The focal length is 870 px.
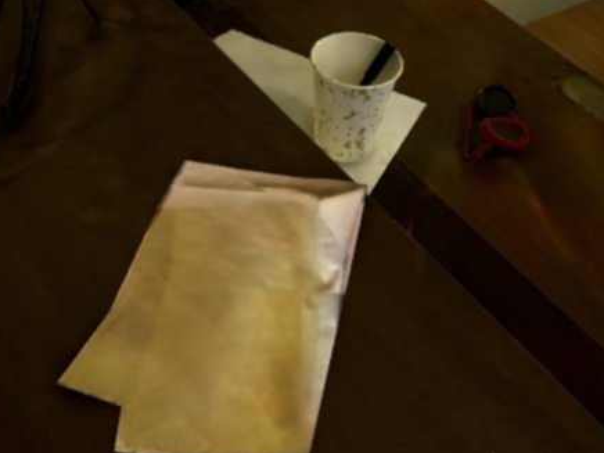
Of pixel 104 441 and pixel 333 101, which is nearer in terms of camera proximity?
pixel 104 441

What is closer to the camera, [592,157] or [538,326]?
[538,326]

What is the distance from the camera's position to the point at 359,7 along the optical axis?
110.3 centimetres

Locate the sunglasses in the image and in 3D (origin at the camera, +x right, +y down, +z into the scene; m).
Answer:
[491, 96], at (0.213, -0.147, 0.987)

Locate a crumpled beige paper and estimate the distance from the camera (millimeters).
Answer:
[254,315], 426 millimeters

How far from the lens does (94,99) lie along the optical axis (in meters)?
0.539

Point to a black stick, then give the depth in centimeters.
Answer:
[374, 71], 84.5 centimeters

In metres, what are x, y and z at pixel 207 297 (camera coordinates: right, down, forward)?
(-0.047, 0.035, 0.433)

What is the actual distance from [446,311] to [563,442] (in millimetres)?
86

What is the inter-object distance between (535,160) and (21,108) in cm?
58.1

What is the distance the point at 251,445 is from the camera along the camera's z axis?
1.251 feet

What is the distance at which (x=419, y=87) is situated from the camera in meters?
0.995

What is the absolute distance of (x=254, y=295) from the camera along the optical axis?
43.4 centimetres

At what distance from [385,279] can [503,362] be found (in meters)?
0.074

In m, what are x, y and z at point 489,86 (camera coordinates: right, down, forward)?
(0.213, -0.159, 0.995)

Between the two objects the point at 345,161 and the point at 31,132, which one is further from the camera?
the point at 345,161

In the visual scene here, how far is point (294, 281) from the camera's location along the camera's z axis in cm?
44.5

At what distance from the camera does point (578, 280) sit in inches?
31.77

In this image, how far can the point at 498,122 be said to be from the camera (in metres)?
0.930

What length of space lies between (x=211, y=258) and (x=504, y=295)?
1.334 ft

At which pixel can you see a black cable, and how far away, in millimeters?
(22, 85), 523 millimeters
